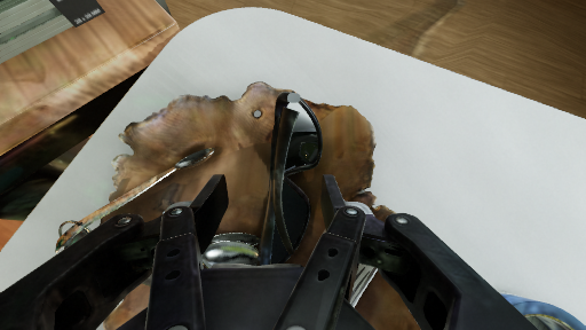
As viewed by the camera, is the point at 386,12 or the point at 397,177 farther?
the point at 386,12

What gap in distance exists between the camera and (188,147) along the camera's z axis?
209 millimetres

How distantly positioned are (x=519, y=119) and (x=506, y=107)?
1.9cm

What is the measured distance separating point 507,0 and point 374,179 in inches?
72.76

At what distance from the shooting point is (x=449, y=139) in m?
0.251

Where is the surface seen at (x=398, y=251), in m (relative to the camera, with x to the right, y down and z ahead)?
(0.041, 0.033, 0.090)

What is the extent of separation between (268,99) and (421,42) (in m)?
1.369

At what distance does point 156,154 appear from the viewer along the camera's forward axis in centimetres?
20.7

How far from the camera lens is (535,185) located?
237 millimetres

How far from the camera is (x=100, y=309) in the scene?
0.262 feet

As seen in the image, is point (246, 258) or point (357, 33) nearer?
point (246, 258)

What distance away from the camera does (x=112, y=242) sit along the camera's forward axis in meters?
0.083

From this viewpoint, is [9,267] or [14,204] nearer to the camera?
[9,267]

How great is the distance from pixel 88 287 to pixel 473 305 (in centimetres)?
11.3

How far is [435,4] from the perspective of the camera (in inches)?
51.80

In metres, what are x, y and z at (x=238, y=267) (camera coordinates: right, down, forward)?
(-0.017, 0.033, 0.075)

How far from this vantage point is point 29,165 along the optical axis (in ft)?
0.972

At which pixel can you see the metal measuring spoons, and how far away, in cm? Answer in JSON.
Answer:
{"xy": [200, 156], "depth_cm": 20.6}
